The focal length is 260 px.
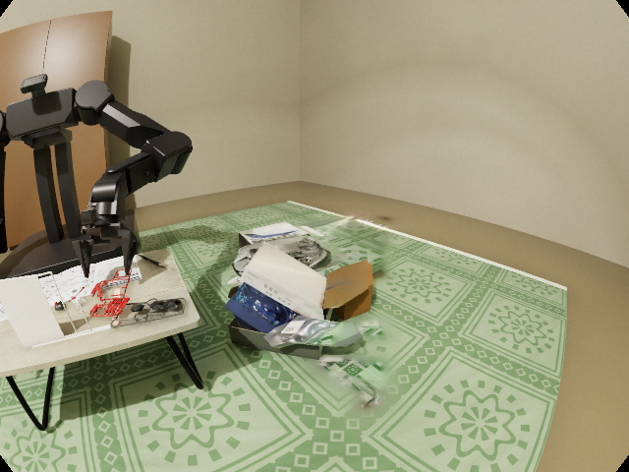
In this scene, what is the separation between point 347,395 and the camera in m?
0.487

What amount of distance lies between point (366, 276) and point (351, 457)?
1.713ft

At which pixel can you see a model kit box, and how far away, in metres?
(297, 288), 0.649 metres

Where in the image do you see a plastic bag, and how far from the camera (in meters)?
(325, 330), 0.567 meters

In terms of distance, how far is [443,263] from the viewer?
108.3 cm

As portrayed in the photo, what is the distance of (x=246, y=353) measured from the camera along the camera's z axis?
0.606 metres

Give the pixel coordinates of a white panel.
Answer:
(31, 328)

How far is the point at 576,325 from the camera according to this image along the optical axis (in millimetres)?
559

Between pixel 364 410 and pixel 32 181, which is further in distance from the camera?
pixel 32 181

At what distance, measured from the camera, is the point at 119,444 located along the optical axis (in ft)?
0.975

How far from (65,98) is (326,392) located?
1097 mm

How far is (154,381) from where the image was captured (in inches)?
18.84

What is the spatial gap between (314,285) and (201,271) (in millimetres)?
555

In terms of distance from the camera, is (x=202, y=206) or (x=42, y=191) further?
(x=202, y=206)

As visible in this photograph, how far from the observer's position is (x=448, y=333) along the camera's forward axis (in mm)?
651

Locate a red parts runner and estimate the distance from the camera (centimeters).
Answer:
[111,307], 36.2 centimeters

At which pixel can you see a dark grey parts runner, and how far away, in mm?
(154,305), 381 mm

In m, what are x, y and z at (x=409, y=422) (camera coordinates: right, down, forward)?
(0.187, 0.368, 0.408)

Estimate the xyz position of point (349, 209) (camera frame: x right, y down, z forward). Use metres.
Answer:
(0.261, -0.195, 1.956)

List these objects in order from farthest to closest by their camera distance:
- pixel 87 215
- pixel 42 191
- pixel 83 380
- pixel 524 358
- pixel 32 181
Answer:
pixel 32 181, pixel 42 191, pixel 524 358, pixel 83 380, pixel 87 215

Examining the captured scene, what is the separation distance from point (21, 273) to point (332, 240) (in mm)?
1333

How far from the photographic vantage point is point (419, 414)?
0.422m
